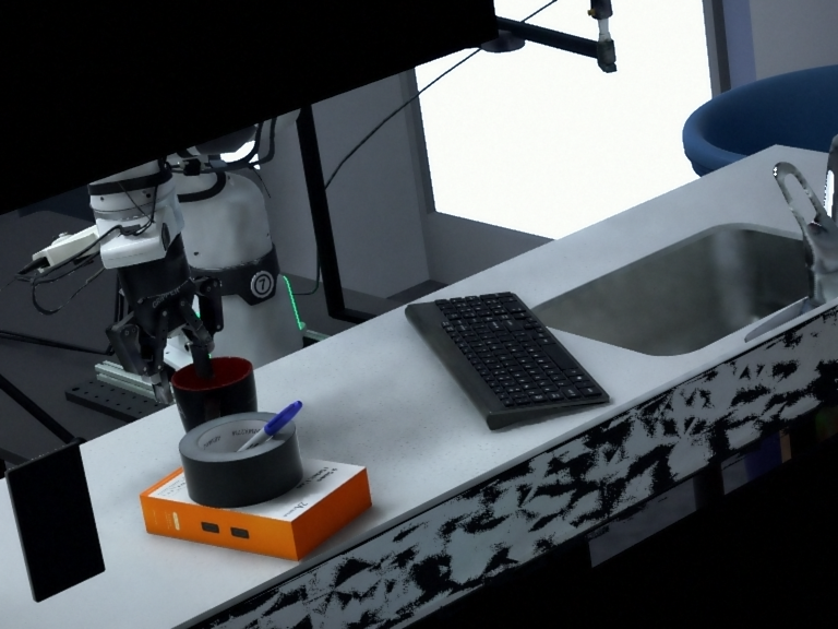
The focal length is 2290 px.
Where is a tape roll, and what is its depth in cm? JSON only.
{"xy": [214, 460], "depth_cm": 220.7}
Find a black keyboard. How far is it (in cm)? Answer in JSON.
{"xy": [504, 339], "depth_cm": 260.0}
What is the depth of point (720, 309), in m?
2.957
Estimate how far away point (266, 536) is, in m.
2.199
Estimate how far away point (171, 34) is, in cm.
173.8
